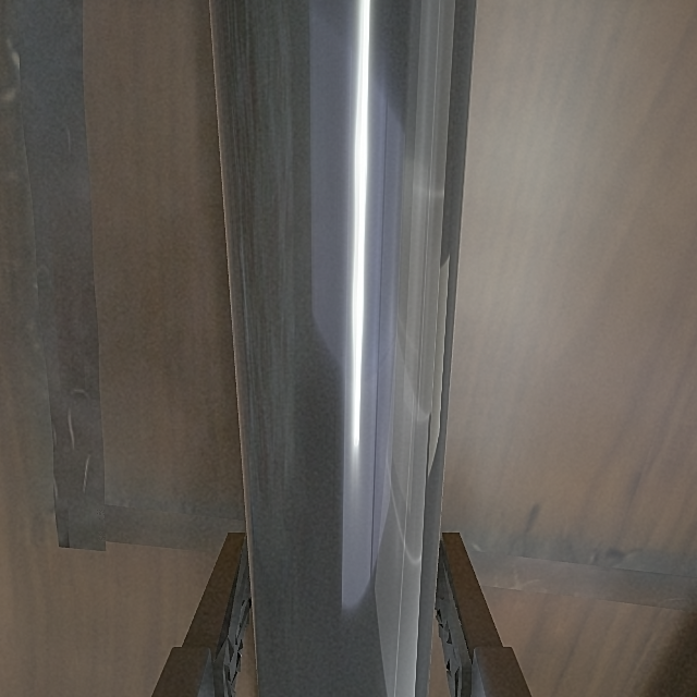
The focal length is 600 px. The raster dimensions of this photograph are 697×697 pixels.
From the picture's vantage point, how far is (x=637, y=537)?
21.0 cm

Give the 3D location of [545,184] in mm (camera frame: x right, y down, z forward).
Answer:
(55, -46, 167)

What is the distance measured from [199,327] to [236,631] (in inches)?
3.50

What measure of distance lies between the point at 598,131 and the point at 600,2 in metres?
0.031

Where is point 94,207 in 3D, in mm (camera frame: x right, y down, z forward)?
(-72, -40, 169)

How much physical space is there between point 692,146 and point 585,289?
0.047m

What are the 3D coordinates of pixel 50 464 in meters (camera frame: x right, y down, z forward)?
(-0.099, 0.039, 0.199)

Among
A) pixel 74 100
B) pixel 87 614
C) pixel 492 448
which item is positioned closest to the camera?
pixel 74 100

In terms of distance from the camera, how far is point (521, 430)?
0.638 ft

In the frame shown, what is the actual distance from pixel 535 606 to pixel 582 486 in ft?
0.174

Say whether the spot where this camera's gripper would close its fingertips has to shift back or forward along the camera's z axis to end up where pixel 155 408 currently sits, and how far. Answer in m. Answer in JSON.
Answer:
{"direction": "forward", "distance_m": 0.038}

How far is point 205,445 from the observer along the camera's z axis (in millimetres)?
196

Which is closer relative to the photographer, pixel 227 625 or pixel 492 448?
pixel 227 625

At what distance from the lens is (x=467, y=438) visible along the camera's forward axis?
0.641ft

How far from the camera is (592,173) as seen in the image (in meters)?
0.165

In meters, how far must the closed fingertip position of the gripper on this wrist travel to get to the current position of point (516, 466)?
0.075

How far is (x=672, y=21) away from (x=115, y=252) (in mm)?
161

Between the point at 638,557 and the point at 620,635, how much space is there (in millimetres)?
37

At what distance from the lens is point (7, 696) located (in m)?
0.237

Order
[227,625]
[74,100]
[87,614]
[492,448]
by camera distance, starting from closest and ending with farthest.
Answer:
[227,625], [74,100], [492,448], [87,614]

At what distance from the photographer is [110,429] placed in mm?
194

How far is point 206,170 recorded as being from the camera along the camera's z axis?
0.165 meters

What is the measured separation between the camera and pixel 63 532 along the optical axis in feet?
0.684

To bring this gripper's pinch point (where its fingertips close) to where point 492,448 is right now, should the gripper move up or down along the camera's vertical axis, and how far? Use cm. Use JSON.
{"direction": "up", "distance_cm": 2.2}

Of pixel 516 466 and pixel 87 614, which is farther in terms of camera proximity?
pixel 87 614

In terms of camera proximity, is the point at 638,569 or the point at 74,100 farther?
the point at 638,569

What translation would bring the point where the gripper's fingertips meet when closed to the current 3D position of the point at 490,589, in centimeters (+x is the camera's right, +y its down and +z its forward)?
(5.3, 3.4, 6.5)
